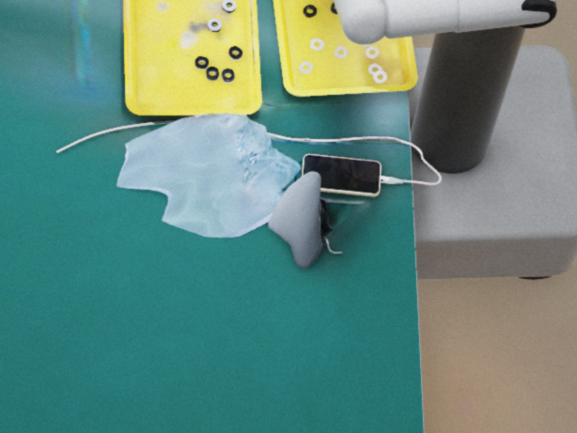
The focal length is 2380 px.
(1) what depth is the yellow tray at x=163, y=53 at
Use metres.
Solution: 4.62
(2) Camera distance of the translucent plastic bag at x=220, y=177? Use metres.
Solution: 4.48
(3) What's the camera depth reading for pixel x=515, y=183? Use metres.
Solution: 5.11
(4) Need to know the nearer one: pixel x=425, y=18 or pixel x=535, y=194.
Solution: pixel x=425, y=18
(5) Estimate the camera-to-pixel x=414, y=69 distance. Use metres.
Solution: 4.61
